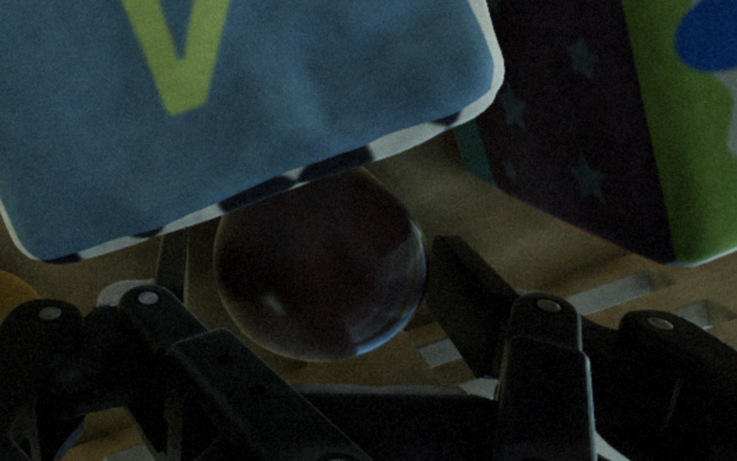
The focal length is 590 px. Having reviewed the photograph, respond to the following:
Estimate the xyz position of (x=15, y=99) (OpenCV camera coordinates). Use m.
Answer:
(-0.049, -0.018, 0.072)

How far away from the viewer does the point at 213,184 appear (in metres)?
0.084

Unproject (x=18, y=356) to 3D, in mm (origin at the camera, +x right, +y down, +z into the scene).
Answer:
(-59, 21, 88)

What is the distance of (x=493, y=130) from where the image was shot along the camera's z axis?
15.0 centimetres

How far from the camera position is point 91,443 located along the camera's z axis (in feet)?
0.588

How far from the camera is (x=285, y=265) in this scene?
0.430ft

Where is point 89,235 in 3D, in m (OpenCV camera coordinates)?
(-0.043, 0.001, 0.083)

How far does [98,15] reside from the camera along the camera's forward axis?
7.3 centimetres

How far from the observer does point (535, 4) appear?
113mm

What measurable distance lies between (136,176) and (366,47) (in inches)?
1.48

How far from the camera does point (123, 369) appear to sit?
0.108m

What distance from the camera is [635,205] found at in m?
0.114

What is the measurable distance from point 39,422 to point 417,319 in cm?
12.2

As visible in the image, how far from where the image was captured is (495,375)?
0.477 ft
